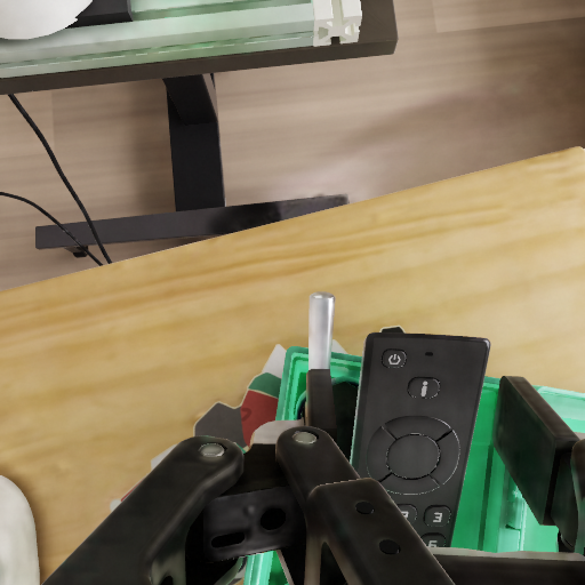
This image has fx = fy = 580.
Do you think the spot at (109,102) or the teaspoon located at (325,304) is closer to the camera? The teaspoon located at (325,304)
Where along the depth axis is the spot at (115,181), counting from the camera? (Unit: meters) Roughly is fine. Around 1.25 m
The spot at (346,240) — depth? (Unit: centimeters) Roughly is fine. Around 25 cm
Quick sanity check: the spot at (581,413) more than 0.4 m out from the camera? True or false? False
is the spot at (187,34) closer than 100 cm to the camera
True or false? True
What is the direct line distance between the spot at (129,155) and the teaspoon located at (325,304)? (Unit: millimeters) Around 1185 mm
